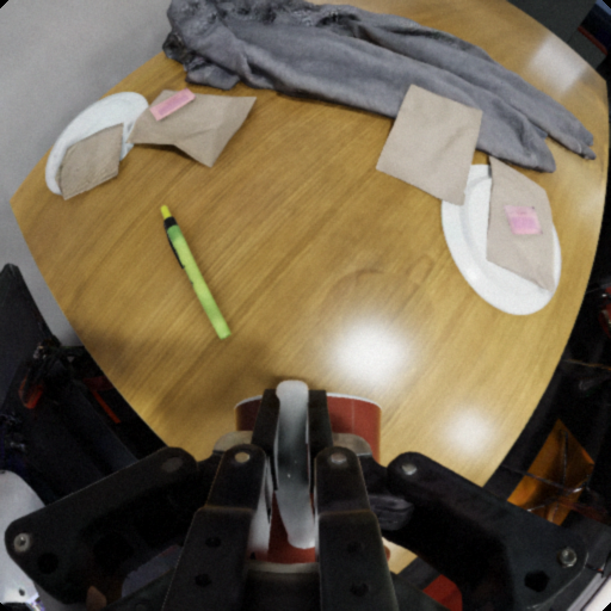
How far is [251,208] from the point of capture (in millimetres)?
276

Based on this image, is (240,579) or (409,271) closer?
(240,579)

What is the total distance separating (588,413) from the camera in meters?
0.966

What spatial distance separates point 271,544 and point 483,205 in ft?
1.138

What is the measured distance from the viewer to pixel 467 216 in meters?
0.267

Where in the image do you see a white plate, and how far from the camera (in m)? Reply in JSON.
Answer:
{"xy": [105, 109], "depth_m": 0.289}

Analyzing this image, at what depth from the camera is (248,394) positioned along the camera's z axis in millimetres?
249

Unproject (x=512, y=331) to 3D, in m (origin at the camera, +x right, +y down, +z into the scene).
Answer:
(0.223, 0.028, 0.261)

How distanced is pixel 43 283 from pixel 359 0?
978 millimetres

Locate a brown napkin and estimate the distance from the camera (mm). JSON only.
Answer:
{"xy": [446, 131], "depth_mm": 282}

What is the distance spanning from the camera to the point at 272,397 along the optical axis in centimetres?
10.4

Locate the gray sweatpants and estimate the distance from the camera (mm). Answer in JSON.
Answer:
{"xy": [325, 66], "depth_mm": 281}

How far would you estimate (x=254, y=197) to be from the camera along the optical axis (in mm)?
278

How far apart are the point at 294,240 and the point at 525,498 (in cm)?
157.8

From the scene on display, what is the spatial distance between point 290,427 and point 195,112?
0.374 metres

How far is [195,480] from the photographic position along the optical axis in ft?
0.208

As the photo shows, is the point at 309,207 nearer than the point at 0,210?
Yes

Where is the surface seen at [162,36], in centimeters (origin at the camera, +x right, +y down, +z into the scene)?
(-28.0, -52.9, 35.4)

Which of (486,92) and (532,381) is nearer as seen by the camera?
(532,381)

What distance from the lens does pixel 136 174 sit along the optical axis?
283mm
